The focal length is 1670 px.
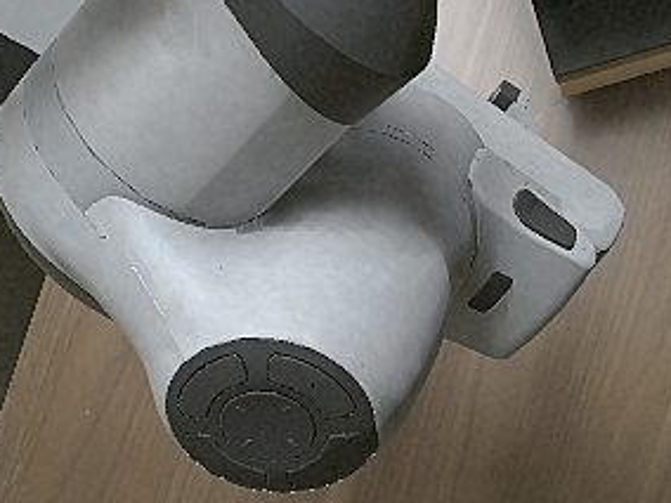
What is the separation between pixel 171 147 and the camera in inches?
21.05

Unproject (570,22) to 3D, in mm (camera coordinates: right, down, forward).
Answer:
(131, -128, 930)

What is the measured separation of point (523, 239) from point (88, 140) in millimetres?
191

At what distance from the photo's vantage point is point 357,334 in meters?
0.54

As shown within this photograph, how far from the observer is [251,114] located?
0.52 metres

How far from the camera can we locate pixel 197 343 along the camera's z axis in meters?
0.53

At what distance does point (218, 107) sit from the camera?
1.714 ft

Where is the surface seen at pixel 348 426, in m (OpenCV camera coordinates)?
(0.004, 0.056, 0.541)

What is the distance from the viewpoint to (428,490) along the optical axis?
3.306 ft

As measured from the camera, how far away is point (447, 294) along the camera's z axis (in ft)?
1.96

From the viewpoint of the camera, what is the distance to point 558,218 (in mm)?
671

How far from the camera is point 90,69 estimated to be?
54.0 cm

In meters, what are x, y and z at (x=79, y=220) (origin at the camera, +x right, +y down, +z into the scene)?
(-0.086, -0.010, 0.556)
